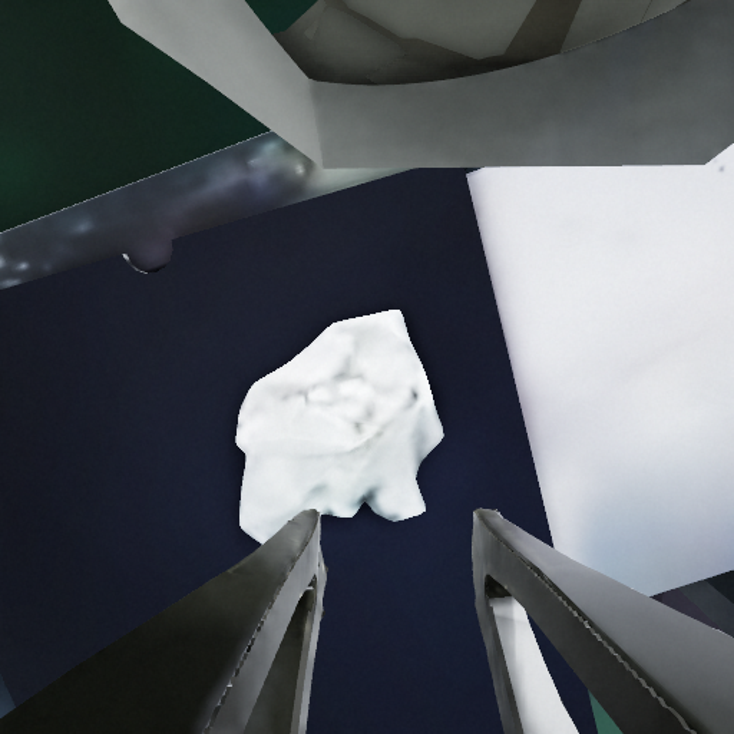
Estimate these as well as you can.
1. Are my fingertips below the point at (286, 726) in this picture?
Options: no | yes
no
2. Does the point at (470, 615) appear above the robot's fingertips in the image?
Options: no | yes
no
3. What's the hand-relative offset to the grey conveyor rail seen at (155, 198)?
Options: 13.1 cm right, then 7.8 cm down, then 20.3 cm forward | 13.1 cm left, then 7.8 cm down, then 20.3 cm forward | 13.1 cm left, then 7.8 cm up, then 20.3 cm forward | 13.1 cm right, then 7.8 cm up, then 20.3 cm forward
13.1 cm left, then 7.8 cm up, then 20.3 cm forward
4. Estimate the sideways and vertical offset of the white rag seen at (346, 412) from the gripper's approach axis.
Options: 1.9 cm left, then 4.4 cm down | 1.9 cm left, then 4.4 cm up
1.9 cm left, then 4.4 cm down
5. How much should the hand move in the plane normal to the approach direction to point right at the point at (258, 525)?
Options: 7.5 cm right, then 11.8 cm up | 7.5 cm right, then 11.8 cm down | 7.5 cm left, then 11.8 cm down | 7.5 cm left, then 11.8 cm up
7.5 cm left, then 11.8 cm down
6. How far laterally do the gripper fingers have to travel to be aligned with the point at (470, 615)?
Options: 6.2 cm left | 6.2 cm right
6.2 cm right
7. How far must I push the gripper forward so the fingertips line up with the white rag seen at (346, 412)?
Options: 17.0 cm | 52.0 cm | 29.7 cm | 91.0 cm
17.0 cm
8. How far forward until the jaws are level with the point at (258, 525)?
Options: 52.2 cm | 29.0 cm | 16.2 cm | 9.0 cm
16.2 cm
